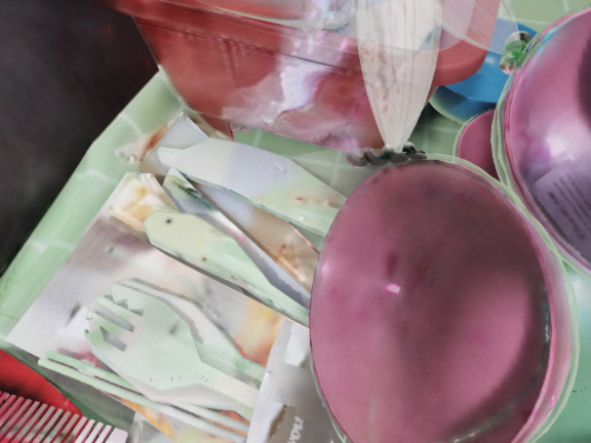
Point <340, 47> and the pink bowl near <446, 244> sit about 11 centimeters from each other.
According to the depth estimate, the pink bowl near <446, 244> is 13 centimeters from the camera.
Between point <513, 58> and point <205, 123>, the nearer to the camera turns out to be point <513, 58>.
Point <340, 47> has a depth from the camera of 20 centimeters.
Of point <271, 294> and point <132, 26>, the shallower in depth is point <271, 294>.
